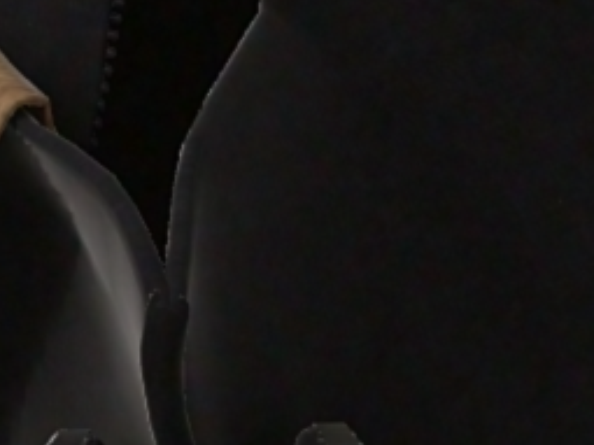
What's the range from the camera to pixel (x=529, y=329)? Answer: 15.0 cm.
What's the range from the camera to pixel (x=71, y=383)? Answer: 13.1 cm.
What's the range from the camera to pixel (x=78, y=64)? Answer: 13.4 cm.
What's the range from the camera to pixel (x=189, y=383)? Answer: 9.6 cm.
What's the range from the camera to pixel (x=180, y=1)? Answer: 33.1 cm.
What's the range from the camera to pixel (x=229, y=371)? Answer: 10.8 cm.
